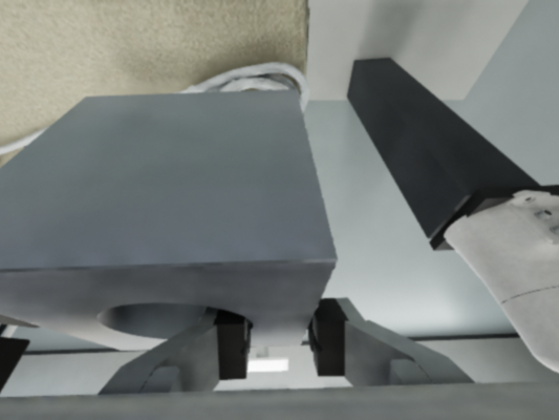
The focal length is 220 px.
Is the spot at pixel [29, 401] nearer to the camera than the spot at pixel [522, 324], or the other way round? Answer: spot at pixel [29, 401]
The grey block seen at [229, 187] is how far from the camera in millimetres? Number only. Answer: 55
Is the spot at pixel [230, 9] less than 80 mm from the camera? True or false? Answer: false
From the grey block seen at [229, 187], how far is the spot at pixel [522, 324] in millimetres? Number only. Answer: 498
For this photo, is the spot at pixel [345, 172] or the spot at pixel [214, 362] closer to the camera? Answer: spot at pixel [214, 362]
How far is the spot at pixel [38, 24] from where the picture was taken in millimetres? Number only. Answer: 163
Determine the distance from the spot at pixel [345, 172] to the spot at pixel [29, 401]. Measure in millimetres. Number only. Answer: 1410
